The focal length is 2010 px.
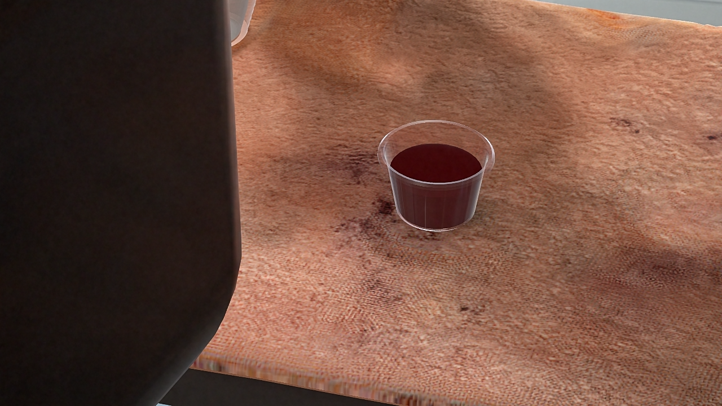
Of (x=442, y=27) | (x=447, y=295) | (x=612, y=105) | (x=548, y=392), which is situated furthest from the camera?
(x=442, y=27)

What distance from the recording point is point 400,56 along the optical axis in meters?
0.880

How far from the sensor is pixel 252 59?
0.883m

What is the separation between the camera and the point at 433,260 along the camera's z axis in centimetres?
76.0

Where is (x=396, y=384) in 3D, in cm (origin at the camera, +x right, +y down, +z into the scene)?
(1.2, 6.3, 69.9)

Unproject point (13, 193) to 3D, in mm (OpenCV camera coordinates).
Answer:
(-59, -2, 342)

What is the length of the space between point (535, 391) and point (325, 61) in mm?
238

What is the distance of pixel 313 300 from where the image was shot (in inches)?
29.11

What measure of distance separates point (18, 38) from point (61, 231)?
42 mm

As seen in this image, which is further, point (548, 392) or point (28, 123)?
point (548, 392)

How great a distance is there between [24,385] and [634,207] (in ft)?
1.493

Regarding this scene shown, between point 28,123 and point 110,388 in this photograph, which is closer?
point 28,123

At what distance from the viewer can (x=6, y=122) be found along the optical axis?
336mm

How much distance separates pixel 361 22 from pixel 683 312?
0.244 metres

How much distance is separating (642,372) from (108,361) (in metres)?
0.345

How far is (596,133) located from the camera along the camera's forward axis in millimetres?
824

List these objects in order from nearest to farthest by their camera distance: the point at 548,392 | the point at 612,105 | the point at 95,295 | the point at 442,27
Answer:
the point at 95,295 < the point at 548,392 < the point at 612,105 < the point at 442,27

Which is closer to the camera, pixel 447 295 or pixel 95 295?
pixel 95 295

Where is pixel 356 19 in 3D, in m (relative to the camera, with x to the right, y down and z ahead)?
(-0.002, -0.083, 0.906)

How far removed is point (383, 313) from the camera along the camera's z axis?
731mm

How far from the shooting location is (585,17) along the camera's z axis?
0.898 metres

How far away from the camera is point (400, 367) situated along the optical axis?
27.77 inches
